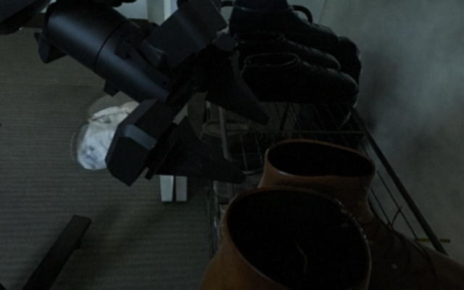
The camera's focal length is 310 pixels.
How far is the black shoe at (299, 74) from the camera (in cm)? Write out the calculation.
Real span ≈ 8.8 cm
Edges: (298, 103), (301, 59)
Span in the image = √((301 − 298)² + (103 − 59)²) = 44 px
Distance = focal length × real span ÷ span in the image = 310 × 8.8 ÷ 44 = 62.0 cm
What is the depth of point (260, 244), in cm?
28.4
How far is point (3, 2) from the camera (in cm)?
22.3
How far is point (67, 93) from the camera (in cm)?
149.5
